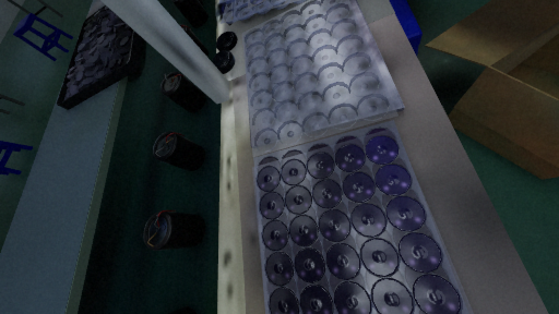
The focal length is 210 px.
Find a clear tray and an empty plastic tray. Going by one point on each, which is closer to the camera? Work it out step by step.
Clear tray: pixel (411, 275), depth ≈ 24.2 cm
Empty plastic tray: pixel (329, 122), depth ≈ 33.9 cm
Comparison: 24.2 < 33.9
Closer: clear tray
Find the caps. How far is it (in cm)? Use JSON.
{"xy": [424, 289], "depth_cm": 23.5}
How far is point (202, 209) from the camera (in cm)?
42.6
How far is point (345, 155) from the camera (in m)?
0.318
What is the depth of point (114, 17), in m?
0.815
